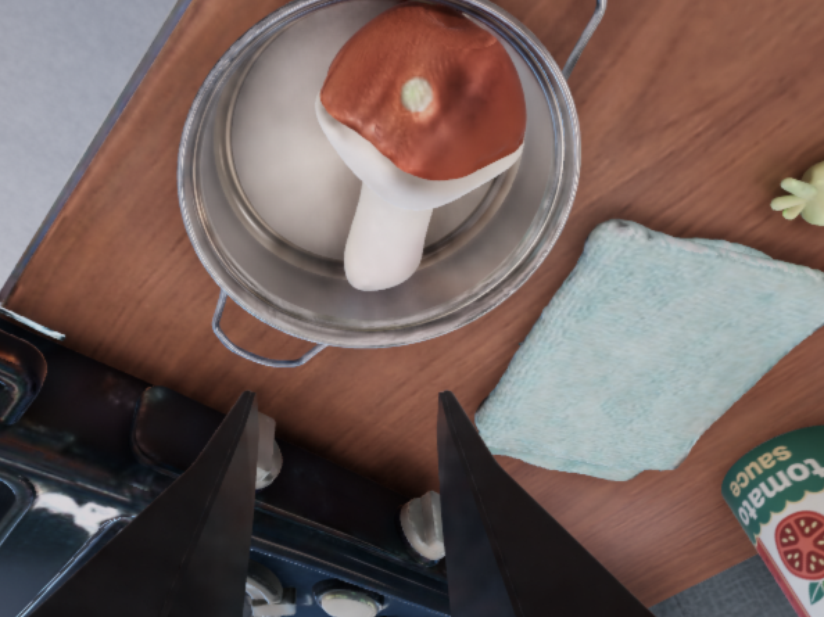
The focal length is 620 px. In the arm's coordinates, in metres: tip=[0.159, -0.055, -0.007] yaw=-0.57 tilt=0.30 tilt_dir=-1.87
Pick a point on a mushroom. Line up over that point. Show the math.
Mushroom: pixel (432, 129)
Where the gripper would land: (331, 245)
Gap right in the image ≈ 0.020 m
Gap up in the image ≈ 0.057 m
Image right, in the arm's axes = (cos(yaw), sin(yaw)) = (cos(-0.57), sin(-0.57)) = (0.842, -0.540)
Image up, in the arm's axes = (-sin(yaw), cos(yaw)) = (0.540, 0.842)
Move = gap right × image right + gap up × image up = 0.020 × (0.842, -0.540) + 0.057 × (0.540, 0.842) = (0.048, 0.037) m
Target = tip + move = (0.159, -0.055) + (0.048, 0.037) = (0.207, -0.018) m
Distance to move = √(0.048² + 0.037²) = 0.061 m
Lined up already (within 0.02 m)? 0.061 ≥ 0.02, so no
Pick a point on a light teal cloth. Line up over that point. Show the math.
Light teal cloth: pixel (658, 318)
Where the gripper would land: (331, 245)
Gap right in the image ≈ 0.112 m
Gap up in the image ≈ -0.030 m
Image right, in the arm's axes = (cos(yaw), sin(yaw)) = (cos(-0.57), sin(-0.57)) = (0.842, -0.540)
Image up, in the arm's axes = (-sin(yaw), cos(yaw)) = (0.540, 0.842)
Move = gap right × image right + gap up × image up = 0.112 × (0.842, -0.540) + (-0.030) × (0.540, 0.842) = (0.078, -0.086) m
Target = tip + move = (0.159, -0.055) + (0.078, -0.086) = (0.237, -0.141) m
Distance to move = √(0.078² + (-0.086)²) = 0.116 m
Lined up already (within 0.02 m)? 0.116 ≥ 0.02, so no
